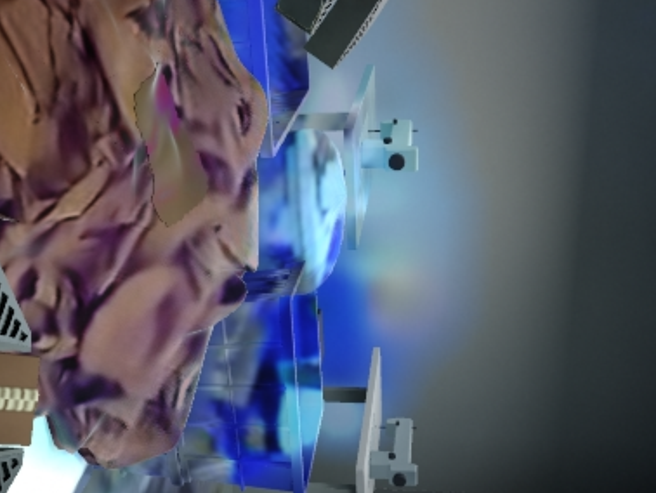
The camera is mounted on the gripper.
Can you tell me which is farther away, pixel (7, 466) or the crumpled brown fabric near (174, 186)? The crumpled brown fabric near (174, 186).
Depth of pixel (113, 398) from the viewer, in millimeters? 794mm.
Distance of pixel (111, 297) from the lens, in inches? 29.0in.
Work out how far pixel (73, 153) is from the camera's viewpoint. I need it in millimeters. 637mm.
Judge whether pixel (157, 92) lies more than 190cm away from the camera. Nope.
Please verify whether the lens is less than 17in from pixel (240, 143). Nope.
